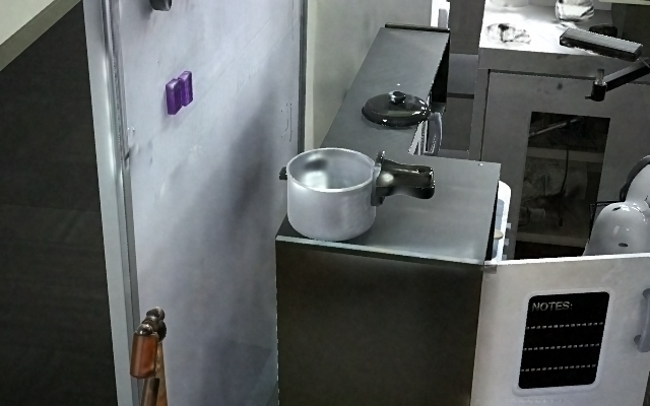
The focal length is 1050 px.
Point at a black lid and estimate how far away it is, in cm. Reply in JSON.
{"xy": [383, 114], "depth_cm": 178.4}
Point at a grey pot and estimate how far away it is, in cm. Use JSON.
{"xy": [334, 182], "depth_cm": 153.0}
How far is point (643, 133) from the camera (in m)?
2.600
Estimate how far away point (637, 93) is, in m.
2.555
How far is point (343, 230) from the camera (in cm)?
143.4
